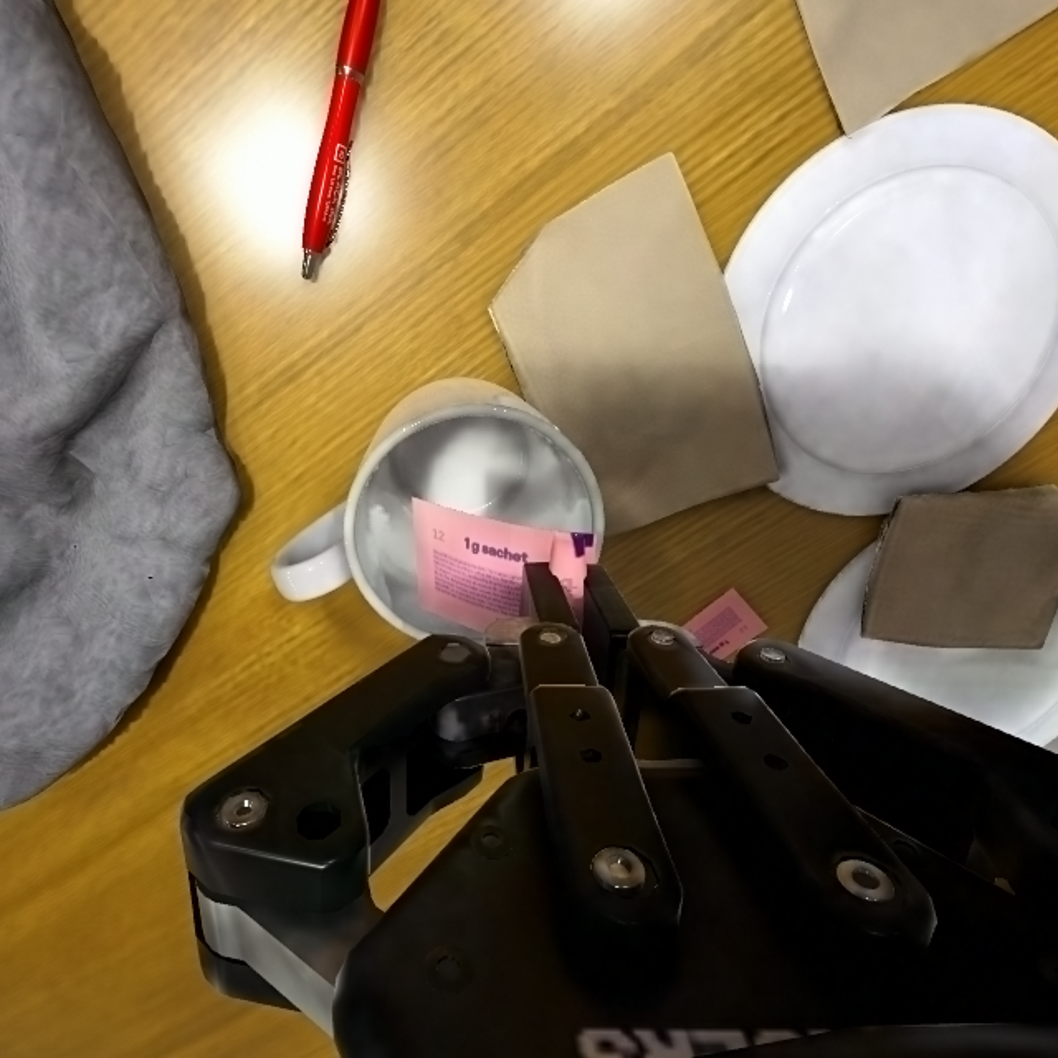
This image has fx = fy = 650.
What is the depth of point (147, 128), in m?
0.289
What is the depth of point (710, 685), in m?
0.108
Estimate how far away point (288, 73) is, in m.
0.282
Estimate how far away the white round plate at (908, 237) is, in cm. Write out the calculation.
Physical size ≈ 18.7 cm
Edge pixels: (886, 115), (963, 489)
Size in pixels = sqrt((963 - 886)^2 + (489 - 115)^2) = 382 px
Distance = focal length * physical size / size in pixels = 650 * 18.7 / 382 = 31.8 cm
